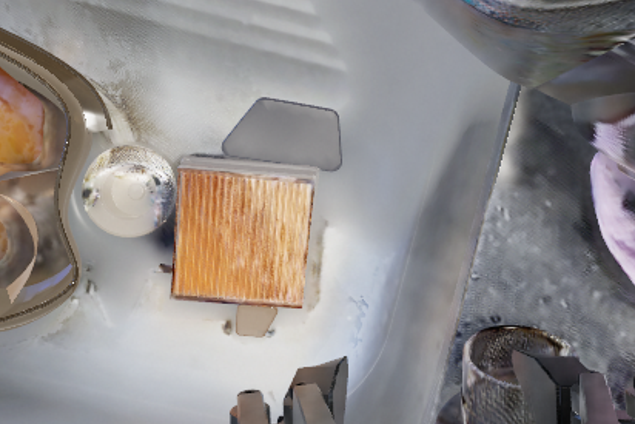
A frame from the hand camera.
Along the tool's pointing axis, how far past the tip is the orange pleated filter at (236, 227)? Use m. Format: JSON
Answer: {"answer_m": 0.252}
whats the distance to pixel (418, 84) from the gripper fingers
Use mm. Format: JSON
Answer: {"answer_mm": 294}
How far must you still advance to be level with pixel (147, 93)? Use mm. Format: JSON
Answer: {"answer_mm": 306}
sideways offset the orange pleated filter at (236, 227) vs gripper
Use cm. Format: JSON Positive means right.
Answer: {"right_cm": -13.2}
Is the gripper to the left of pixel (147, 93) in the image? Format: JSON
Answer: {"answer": false}
